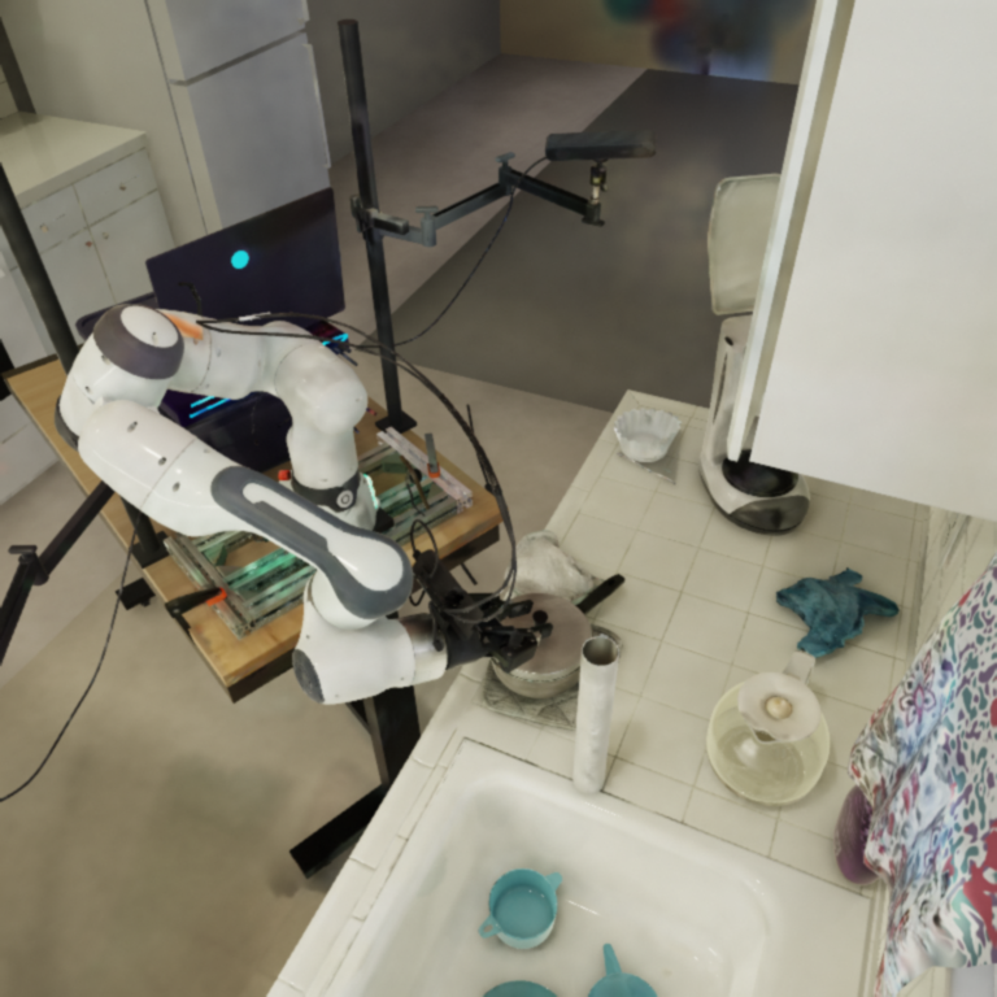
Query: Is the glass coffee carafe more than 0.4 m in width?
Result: no
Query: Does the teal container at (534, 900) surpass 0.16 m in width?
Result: no
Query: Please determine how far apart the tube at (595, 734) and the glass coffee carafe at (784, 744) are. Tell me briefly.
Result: It comes to 0.24 m.
